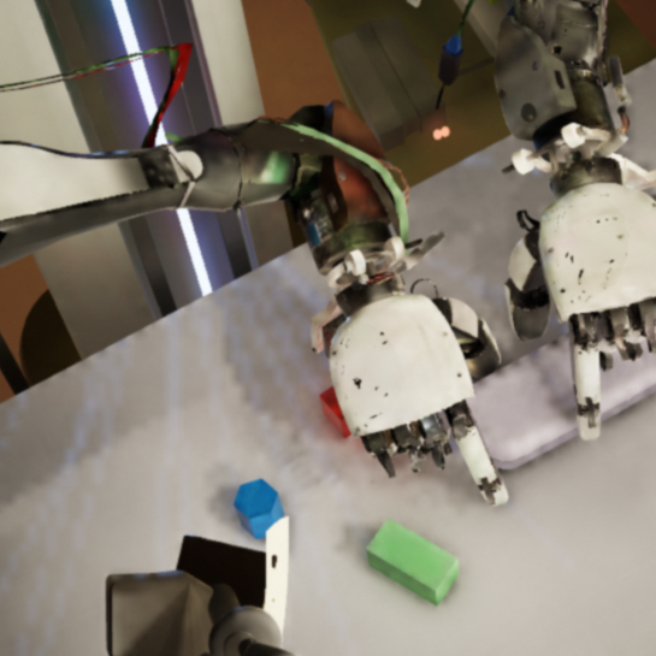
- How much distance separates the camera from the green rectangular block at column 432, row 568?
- 101.4 cm
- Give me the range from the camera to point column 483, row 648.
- 100.9 cm
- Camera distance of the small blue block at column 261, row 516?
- 104.7 cm
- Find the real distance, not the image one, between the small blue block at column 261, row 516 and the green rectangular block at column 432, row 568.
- 12.9 cm
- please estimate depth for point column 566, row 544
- 104.4 cm
